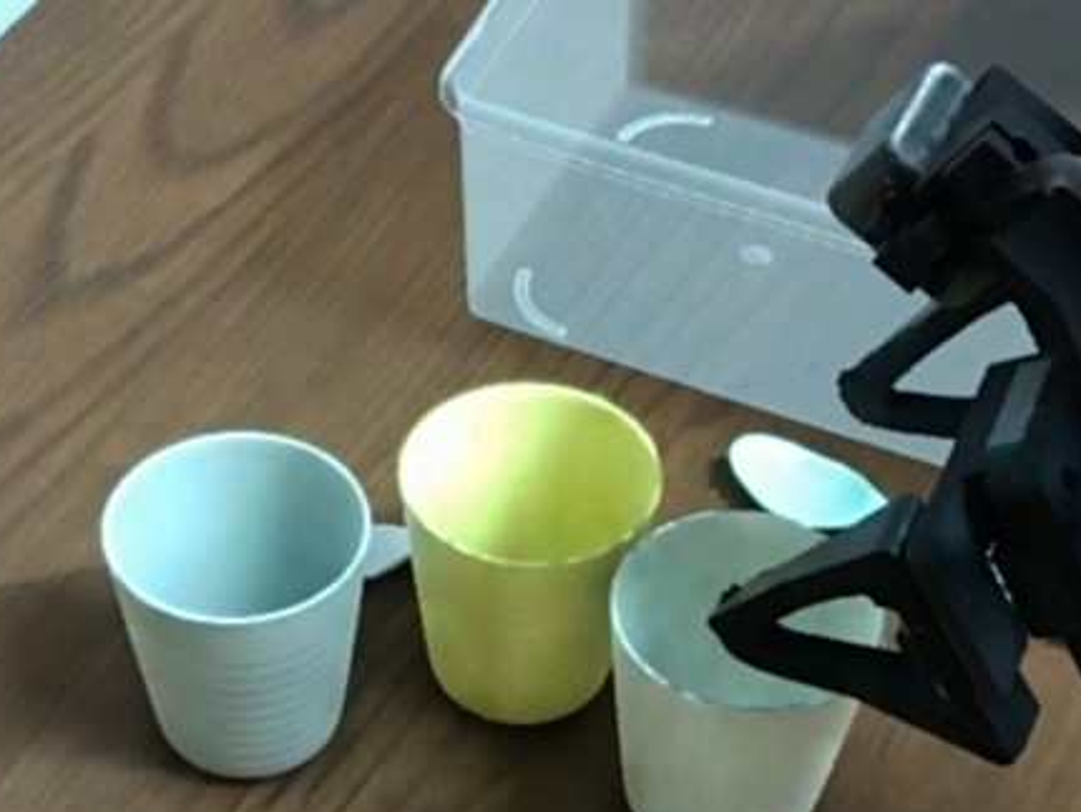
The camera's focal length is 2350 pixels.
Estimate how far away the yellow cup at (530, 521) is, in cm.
71.6
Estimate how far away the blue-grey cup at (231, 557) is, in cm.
69.8
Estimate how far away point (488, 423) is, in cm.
71.4
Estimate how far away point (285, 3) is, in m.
0.989
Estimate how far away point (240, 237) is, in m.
0.889
